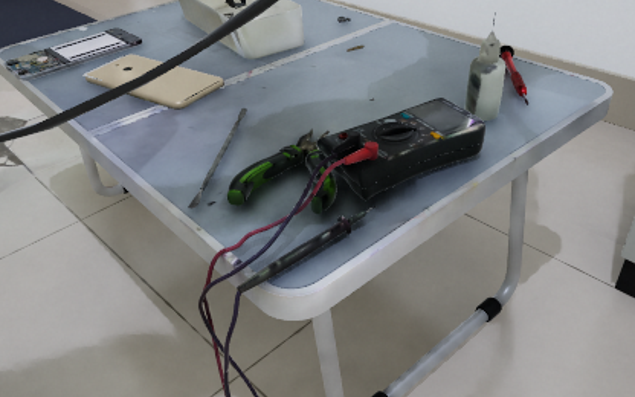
1. How far away from the viewer does the disassembled phone at x=103, y=45 sit (m)?
0.701
2. Estimate the extra distance from the camera to point x=110, y=148 compared with the black test probe at x=304, y=252. In m, please.
0.137
3. What is the depth value of point x=61, y=64 (m)?
0.659
4. How far from the camera would you say point x=571, y=384 is (m)?
0.589
5. So how far away from us is point x=550, y=362 in this picture (m)?
0.611
6. the camera and point x=70, y=40 less than 0.5 m apart? Answer yes or no.
No
7. So how far away from us is point x=364, y=139 in this picture (m)?
0.439
